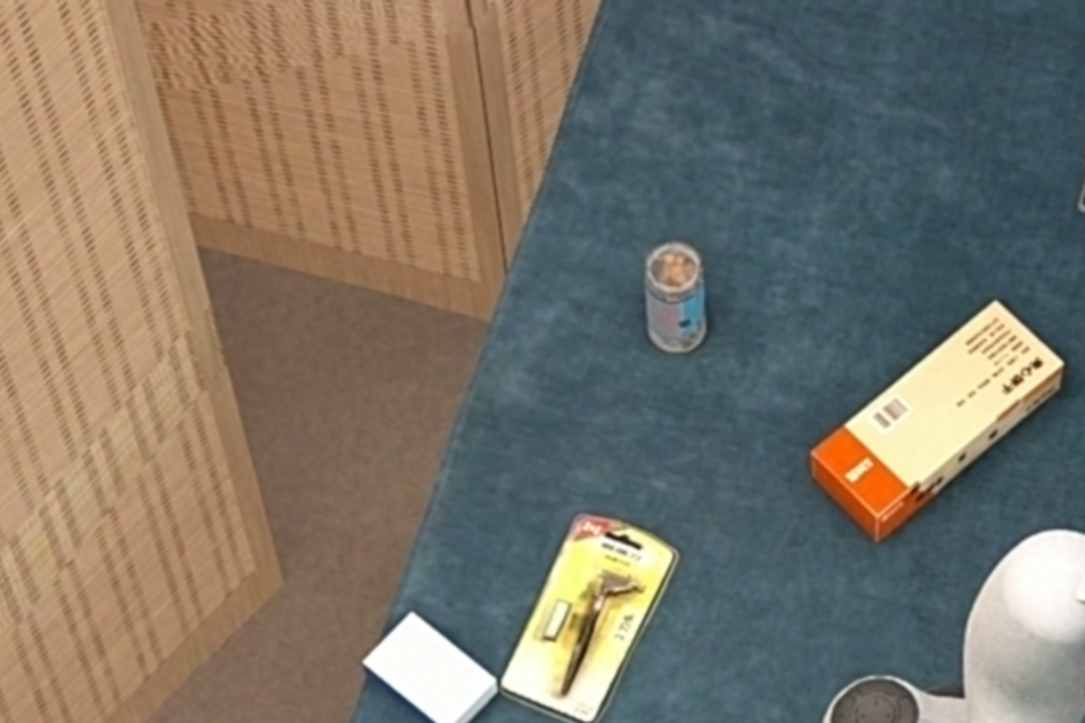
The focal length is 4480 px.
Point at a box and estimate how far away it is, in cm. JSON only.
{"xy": [885, 488], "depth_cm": 397.9}
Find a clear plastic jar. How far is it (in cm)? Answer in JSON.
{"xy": [674, 333], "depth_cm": 407.6}
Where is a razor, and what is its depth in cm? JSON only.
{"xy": [580, 656], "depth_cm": 396.9}
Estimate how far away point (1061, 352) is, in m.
4.082
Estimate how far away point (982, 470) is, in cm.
403.7
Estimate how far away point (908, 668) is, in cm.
396.0
